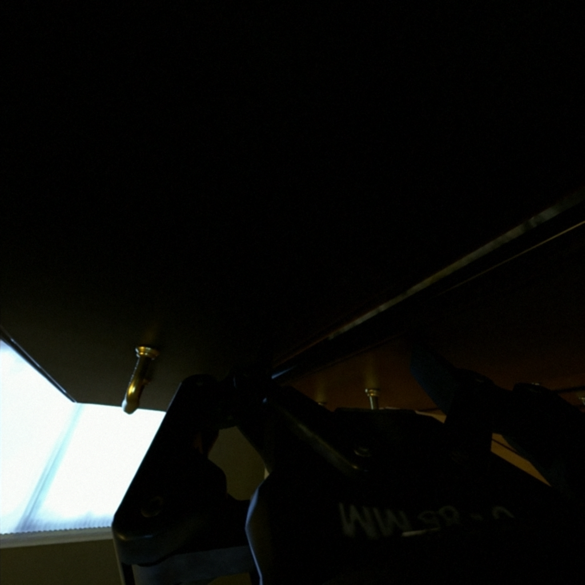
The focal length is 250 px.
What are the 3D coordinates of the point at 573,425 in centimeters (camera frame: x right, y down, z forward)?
(9.4, 4.5, 8.3)

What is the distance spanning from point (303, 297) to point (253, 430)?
6.1 cm

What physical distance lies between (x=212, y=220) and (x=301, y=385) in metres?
0.211

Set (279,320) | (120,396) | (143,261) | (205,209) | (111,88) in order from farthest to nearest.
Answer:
(120,396), (279,320), (143,261), (205,209), (111,88)

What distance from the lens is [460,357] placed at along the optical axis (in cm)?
17.1

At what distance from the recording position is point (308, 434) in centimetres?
7.2

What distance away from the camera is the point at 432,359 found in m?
0.131

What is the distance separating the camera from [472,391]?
3.89 inches

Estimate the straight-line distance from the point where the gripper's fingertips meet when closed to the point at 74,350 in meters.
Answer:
0.193

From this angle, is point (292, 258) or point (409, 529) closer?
point (409, 529)

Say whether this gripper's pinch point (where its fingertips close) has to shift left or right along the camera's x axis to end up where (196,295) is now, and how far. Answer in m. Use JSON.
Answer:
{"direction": "left", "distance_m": 0.075}

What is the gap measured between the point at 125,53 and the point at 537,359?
0.253 metres

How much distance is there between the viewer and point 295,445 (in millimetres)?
75

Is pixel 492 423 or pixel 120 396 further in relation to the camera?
pixel 120 396

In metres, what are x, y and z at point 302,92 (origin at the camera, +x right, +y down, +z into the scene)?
(0.002, -0.040, 0.049)

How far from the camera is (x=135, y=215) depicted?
0.077 metres

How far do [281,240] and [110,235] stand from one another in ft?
0.192

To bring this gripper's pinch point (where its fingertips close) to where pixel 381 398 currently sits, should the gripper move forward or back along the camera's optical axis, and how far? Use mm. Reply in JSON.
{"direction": "forward", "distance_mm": 126}

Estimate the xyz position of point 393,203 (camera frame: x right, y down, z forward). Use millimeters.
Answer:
(29, -25, 70)

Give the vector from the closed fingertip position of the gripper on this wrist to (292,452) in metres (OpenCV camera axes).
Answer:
(-0.031, 0.012, -0.094)

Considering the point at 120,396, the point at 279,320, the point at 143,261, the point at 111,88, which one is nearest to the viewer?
the point at 111,88

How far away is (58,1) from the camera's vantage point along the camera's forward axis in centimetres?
4.1

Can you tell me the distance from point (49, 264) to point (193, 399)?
8.0 cm

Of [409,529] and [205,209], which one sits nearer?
[409,529]

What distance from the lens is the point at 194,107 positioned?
0.172 ft

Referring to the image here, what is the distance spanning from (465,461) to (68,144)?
0.126m

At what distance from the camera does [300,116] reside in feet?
0.174
